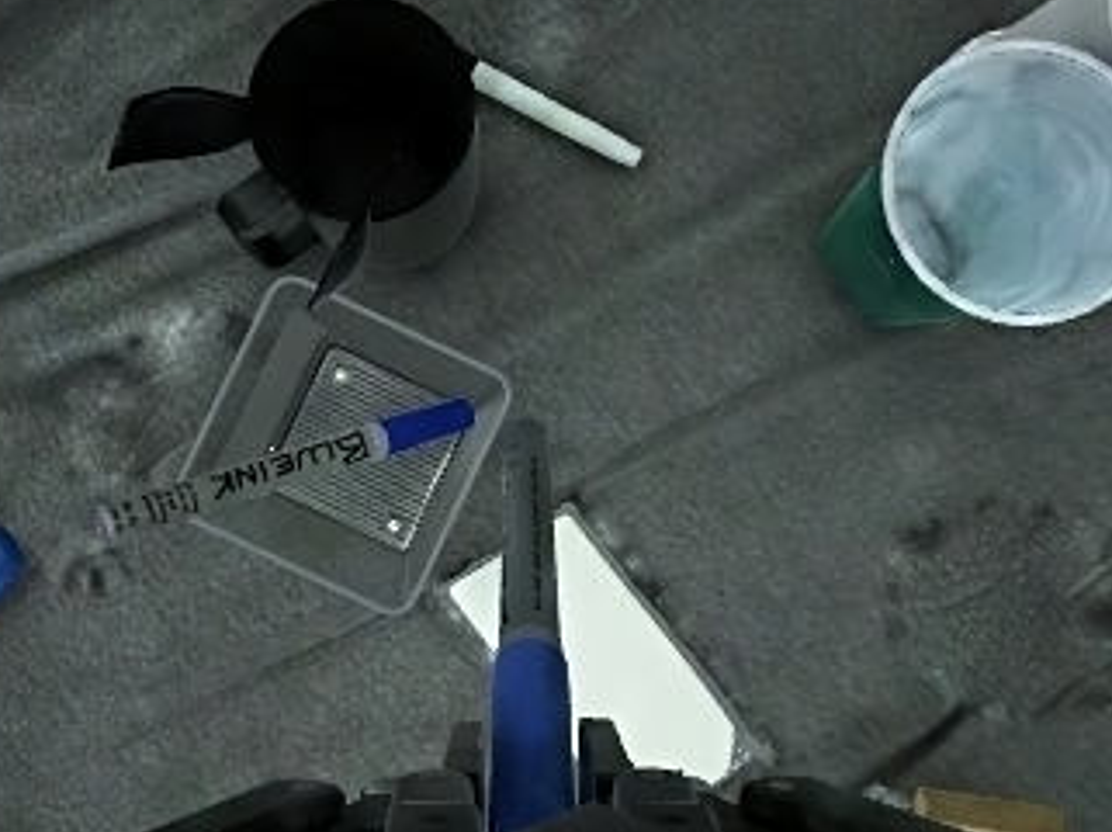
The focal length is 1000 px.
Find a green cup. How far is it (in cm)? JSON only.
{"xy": [968, 234], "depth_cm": 45.1}
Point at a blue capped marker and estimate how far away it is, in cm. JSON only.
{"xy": [517, 594], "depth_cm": 23.3}
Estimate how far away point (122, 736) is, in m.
0.455
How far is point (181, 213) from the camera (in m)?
0.459
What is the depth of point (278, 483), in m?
0.388
